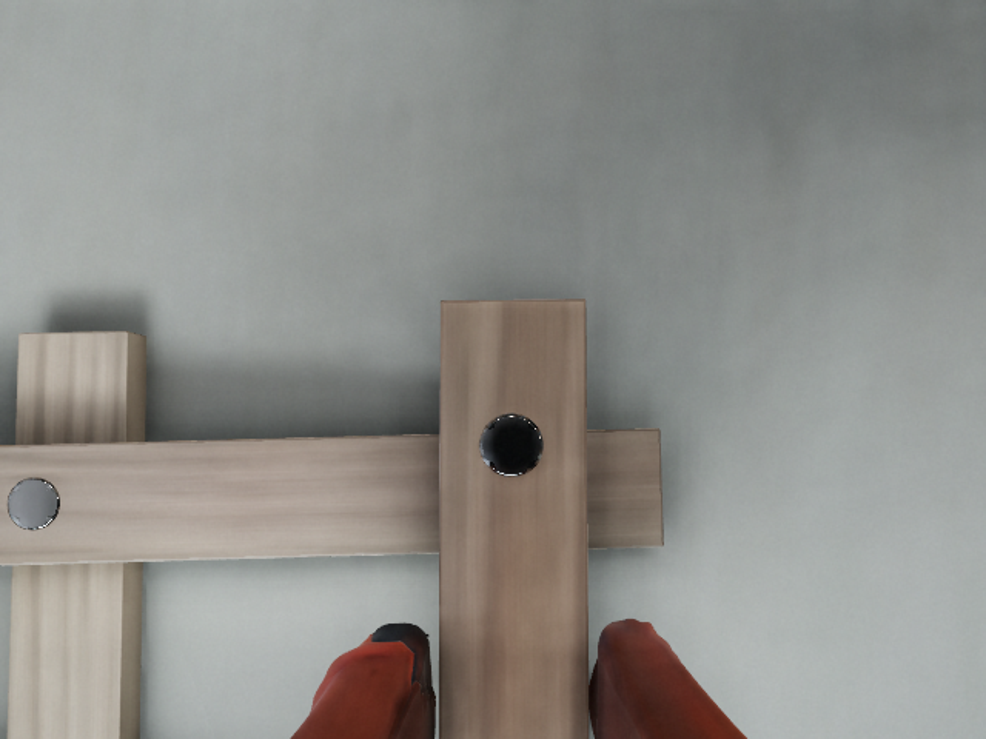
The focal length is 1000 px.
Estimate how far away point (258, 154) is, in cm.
16.3
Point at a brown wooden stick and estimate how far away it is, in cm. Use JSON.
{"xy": [529, 373], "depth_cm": 12.0}
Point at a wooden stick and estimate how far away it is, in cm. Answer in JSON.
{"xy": [222, 519], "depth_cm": 14.6}
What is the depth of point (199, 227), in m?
0.163
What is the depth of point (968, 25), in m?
0.155
